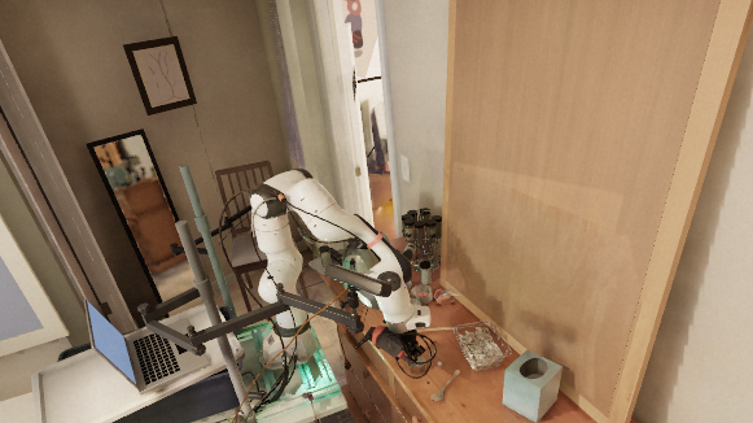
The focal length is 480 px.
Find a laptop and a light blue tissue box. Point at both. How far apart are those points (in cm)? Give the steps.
Laptop: pixel (144, 358), depth ≈ 157.8 cm
Light blue tissue box: pixel (533, 383), depth ≈ 126.8 cm
Difference in the image plane ≈ 118.9 cm
Depth difference = 157.8 − 126.8 = 31.0 cm
Straight-line distance = √(difference in the image plane² + depth difference²) = √(118.9² + 31.0²) = 122.9 cm
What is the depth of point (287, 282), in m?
1.56
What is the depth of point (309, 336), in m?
1.76
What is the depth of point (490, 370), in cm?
150.8
